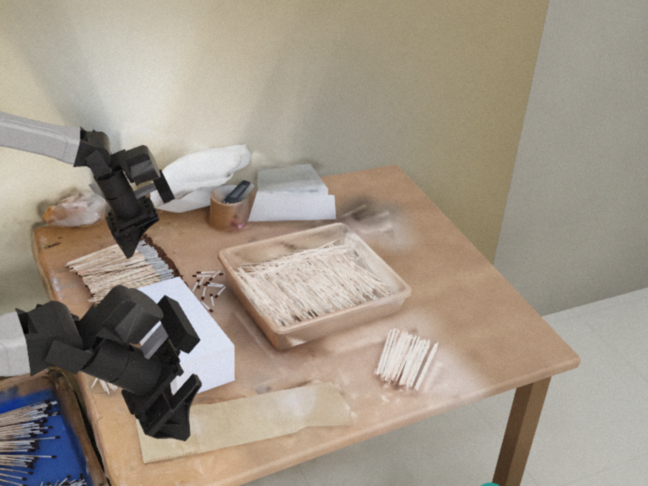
Prompt: Distance from camera: which is greater, the spot at pixel (x=336, y=417) or the spot at pixel (x=2, y=405)?
Response: The spot at pixel (x=2, y=405).

Prompt: Determine the distance from the tan cardboard strip located at (x=243, y=420) to the stick tray located at (x=314, y=303). Round it.
Response: About 0.3 m.

Prompt: please estimate depth for the stick tray located at (x=314, y=303)
Round it.
Response: About 1.7 m.

